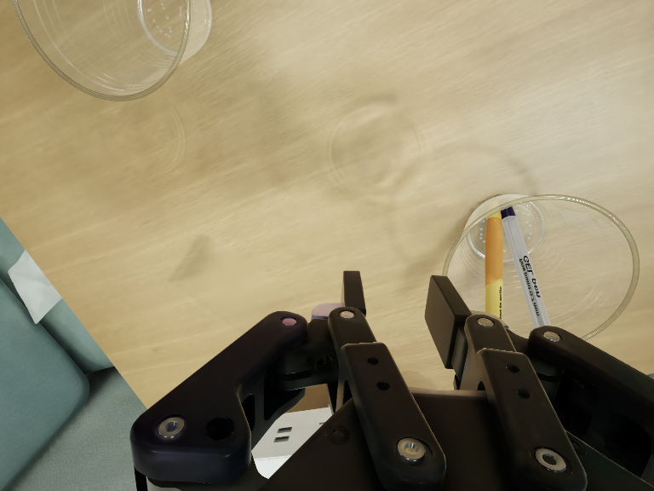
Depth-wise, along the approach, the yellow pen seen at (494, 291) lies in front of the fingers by 56 mm.
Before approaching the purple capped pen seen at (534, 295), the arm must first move 93 mm to the right and 28 mm down.
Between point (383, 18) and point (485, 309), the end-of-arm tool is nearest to point (485, 309).
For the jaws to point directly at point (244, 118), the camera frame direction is up.
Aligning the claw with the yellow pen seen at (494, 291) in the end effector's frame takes 70 mm to the right and 27 mm down.
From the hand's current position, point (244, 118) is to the left.
